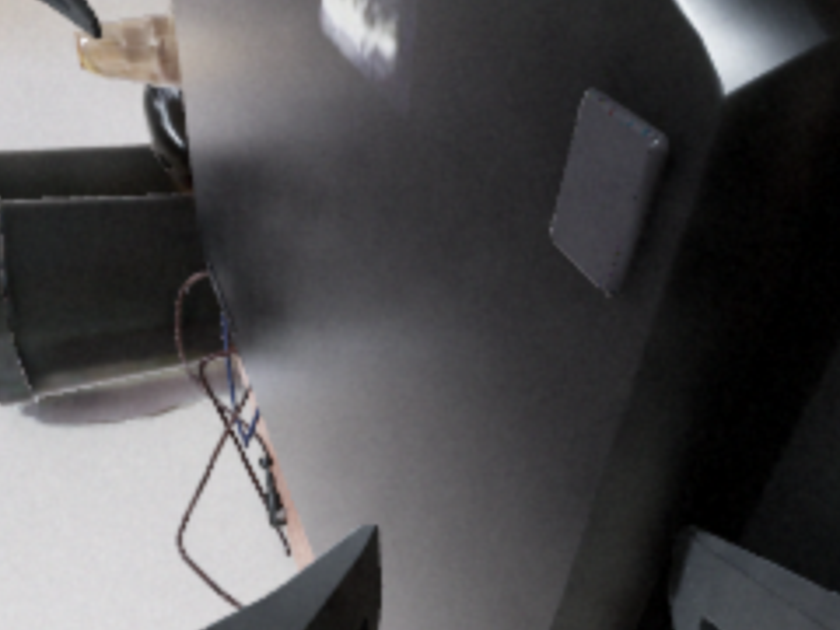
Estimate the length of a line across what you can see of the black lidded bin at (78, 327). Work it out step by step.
Physical span ~ 16.2 cm
Edges: (82, 200), (85, 388)
Apparent span = sqrt((85 - 82)**2 + (388 - 200)**2) = 188 px
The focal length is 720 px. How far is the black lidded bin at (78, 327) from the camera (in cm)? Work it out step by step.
Distance from the camera = focal length * physical span / apparent span = 720 * 16.2 / 188 = 62.0 cm
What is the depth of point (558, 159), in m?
0.091
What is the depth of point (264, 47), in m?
0.213
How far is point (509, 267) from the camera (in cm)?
10.7
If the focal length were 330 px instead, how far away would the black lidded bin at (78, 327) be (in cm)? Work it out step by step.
Distance from the camera = focal length * physical span / apparent span = 330 * 16.2 / 188 = 28.4 cm
